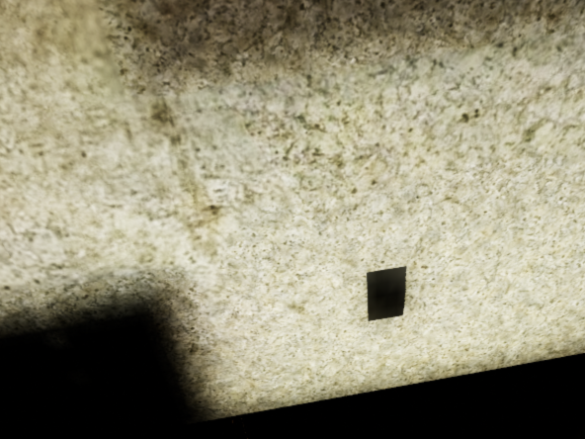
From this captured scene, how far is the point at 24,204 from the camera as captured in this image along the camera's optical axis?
0.612 m

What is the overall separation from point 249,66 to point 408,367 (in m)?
0.623

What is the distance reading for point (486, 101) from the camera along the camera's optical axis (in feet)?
2.031

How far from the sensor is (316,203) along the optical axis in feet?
2.198

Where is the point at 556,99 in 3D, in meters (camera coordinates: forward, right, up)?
(0.631, 0.339, 0.154)

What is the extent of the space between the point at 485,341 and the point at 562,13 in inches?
22.07

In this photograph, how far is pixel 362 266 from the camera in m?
0.745

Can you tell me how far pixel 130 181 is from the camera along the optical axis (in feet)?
2.016

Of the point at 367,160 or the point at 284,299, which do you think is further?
the point at 284,299

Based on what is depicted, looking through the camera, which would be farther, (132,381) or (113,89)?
(132,381)

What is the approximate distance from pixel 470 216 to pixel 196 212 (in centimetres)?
39.8

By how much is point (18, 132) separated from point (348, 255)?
460mm

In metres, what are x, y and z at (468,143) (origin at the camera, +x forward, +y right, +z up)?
(0.650, 0.234, 0.100)

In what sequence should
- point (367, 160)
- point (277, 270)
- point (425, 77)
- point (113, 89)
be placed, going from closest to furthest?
point (113, 89), point (425, 77), point (367, 160), point (277, 270)

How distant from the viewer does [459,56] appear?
1.905 feet

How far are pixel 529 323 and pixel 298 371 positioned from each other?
0.424 meters

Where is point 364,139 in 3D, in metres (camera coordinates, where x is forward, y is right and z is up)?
(0.626, 0.092, 0.102)

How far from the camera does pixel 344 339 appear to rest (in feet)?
2.729

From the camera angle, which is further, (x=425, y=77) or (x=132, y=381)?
(x=132, y=381)

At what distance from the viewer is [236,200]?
2.134 ft

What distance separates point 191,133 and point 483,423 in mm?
887

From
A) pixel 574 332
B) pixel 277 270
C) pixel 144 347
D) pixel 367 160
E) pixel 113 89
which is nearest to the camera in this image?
pixel 113 89

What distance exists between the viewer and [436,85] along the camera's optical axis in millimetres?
597
